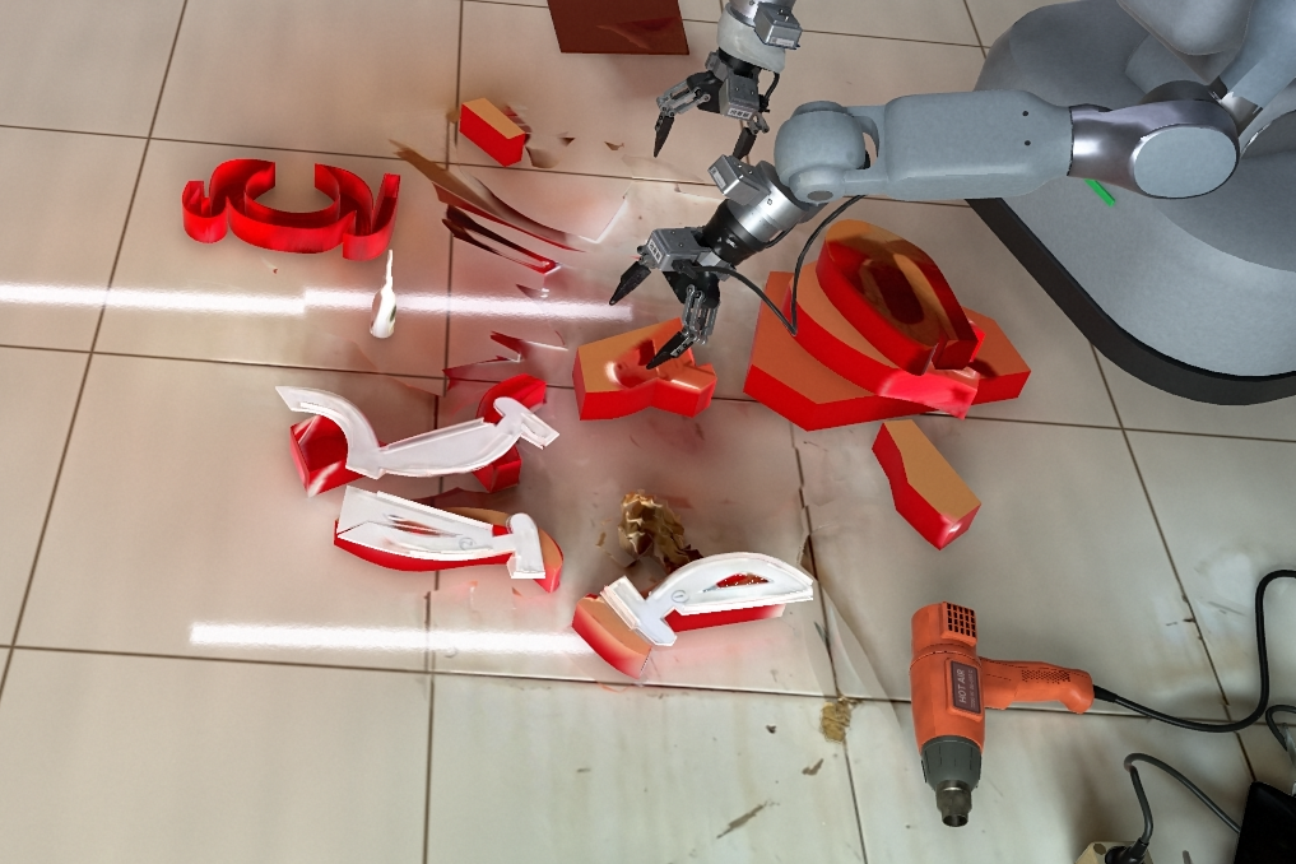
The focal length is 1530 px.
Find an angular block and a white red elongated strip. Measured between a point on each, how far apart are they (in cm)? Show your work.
Angular block: pixel (950, 507), depth ≈ 167.5 cm
White red elongated strip: pixel (361, 509), depth ≈ 159.7 cm
Difference in the image plane ≈ 63.7 cm
Depth difference = 167.5 − 159.7 = 7.8 cm
Distance = √(difference in the image plane² + depth difference²) = √(63.7² + 7.8²) = 64.2 cm
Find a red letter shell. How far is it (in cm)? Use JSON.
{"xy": [214, 217], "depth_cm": 189.6}
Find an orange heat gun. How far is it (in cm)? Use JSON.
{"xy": [957, 678], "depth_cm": 148.5}
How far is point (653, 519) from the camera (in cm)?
164.4
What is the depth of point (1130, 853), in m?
1.380
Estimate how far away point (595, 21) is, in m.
2.346
